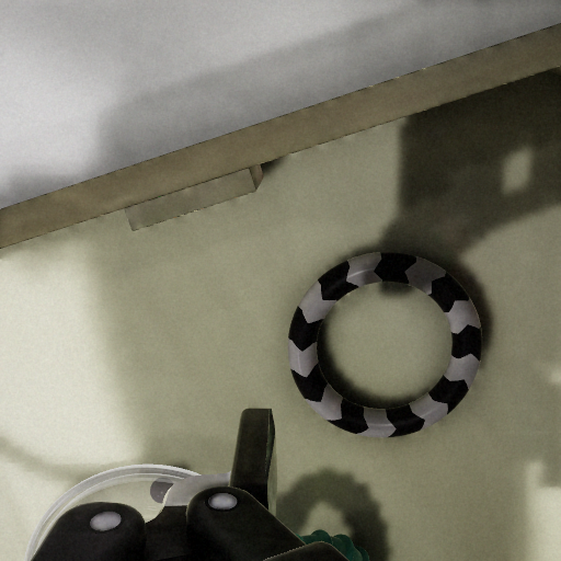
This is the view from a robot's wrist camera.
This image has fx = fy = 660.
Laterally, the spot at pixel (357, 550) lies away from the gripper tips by 0.9cm to the left.
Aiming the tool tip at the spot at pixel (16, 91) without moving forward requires 11.4cm to the left and 8.4cm up.
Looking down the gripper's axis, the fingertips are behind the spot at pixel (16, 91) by 5.5cm.
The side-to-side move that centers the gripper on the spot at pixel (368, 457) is 0.5cm to the left.
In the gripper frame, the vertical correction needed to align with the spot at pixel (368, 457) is 3.3cm down.
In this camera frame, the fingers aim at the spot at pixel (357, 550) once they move down.
